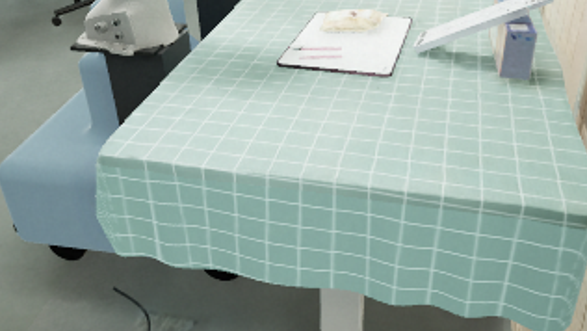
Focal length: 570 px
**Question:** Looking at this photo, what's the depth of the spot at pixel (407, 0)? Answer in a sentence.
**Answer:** From the lens, the spot at pixel (407, 0) is about 138.1 cm away.

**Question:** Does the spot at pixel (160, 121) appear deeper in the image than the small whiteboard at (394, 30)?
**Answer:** no

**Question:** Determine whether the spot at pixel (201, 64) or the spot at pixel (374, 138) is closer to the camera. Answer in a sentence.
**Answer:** Comparing the spot at pixel (201, 64) and the spot at pixel (374, 138), the smaller distance from the camera belongs to the spot at pixel (374, 138).

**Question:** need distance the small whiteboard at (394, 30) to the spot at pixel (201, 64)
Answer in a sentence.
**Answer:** The actual distance between the small whiteboard at (394, 30) and the spot at pixel (201, 64) is close to 41.9 cm.

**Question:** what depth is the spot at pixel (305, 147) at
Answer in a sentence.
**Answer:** From the look of it, the spot at pixel (305, 147) is 86.1 cm from the camera.

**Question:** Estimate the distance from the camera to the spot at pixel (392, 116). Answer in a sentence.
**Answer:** From the lens, the spot at pixel (392, 116) is about 92.9 cm away.

